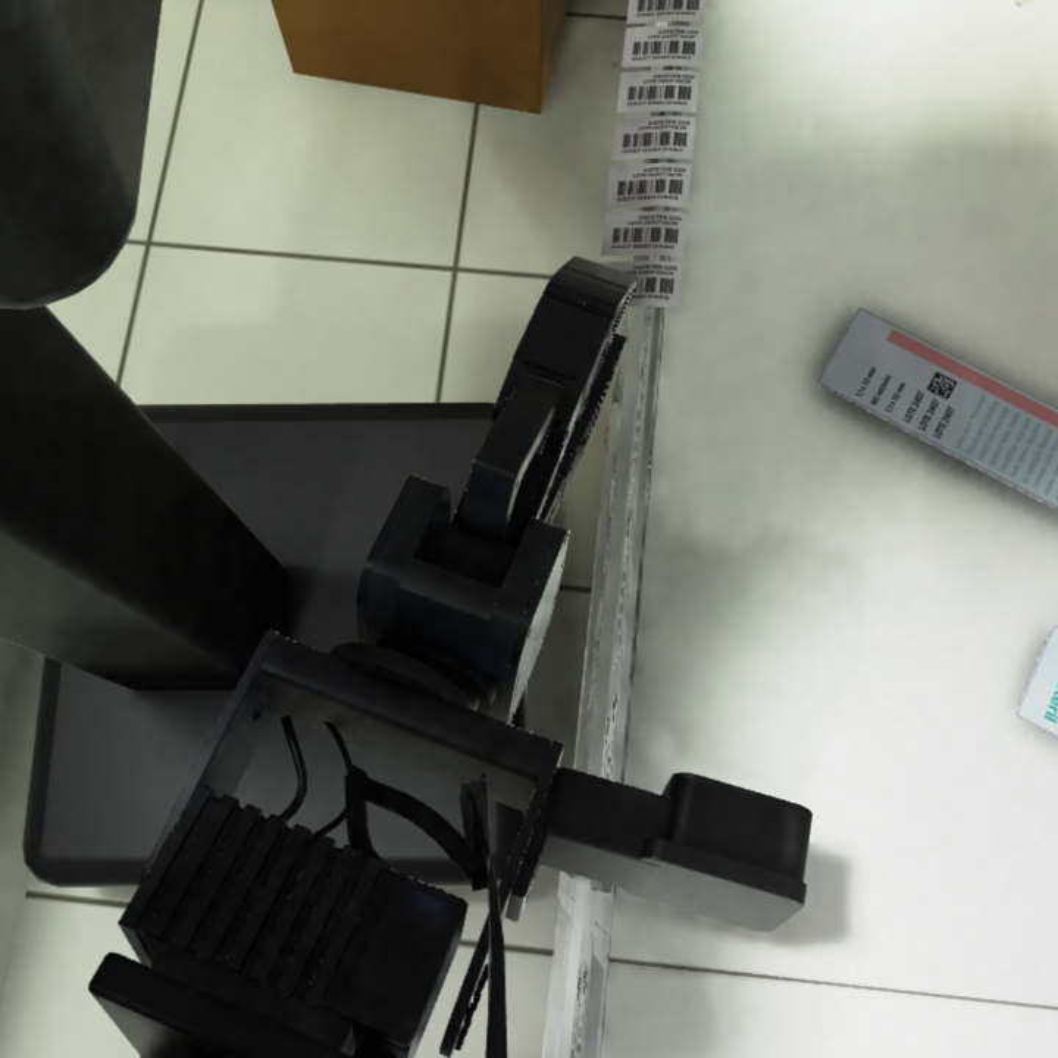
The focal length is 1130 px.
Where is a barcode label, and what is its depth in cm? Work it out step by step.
Pixel: (666, 185)
Edges: (608, 186), (689, 184)
Size in the image = √((689 − 608)² + (186 − 184)²) = 81 px
Physical size ≈ 3.3 cm
Depth = focal length × physical size ÷ size in the image = 1130 × 3.3 ÷ 81 = 46.0 cm
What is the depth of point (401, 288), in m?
1.670
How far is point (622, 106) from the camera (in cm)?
47.8
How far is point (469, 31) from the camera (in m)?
1.599
